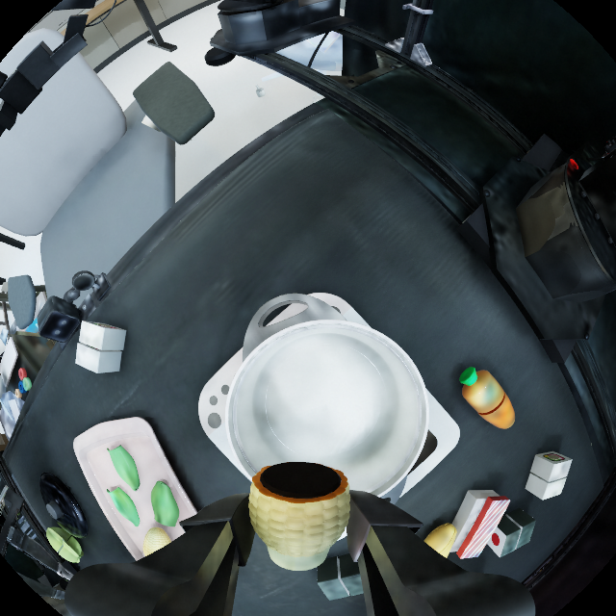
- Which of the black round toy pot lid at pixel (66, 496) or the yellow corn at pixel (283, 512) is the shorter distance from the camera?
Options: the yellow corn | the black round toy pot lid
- the yellow corn
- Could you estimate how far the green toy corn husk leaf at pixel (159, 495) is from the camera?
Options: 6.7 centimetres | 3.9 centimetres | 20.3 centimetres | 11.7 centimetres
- 20.3 centimetres
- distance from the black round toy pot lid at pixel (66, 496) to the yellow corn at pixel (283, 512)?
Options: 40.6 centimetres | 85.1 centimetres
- 40.6 centimetres
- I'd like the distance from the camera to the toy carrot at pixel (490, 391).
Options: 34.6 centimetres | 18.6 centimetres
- 18.6 centimetres
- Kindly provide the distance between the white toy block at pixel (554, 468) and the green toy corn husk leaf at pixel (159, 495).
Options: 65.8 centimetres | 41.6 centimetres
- 41.6 centimetres
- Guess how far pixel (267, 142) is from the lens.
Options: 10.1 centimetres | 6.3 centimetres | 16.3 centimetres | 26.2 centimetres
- 26.2 centimetres
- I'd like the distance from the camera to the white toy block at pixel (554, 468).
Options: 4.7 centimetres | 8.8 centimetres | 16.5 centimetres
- 16.5 centimetres
